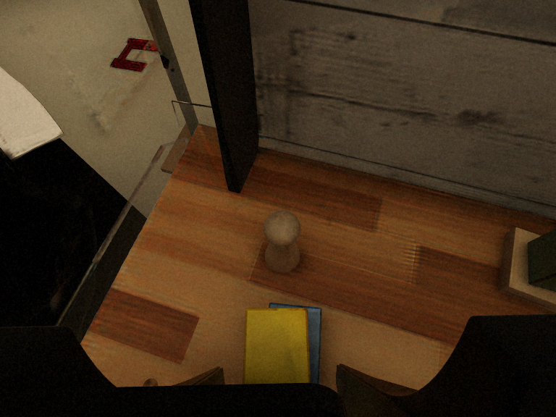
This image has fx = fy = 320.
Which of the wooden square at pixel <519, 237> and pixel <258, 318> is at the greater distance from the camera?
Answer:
wooden square at pixel <519, 237>
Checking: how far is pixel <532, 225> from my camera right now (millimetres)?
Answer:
226
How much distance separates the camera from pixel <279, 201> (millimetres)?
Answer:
238
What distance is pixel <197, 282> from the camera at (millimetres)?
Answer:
212
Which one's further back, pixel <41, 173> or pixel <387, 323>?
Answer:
pixel <41, 173>
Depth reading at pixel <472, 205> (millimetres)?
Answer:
234
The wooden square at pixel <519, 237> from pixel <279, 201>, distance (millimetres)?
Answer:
164
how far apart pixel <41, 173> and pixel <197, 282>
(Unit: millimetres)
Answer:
226
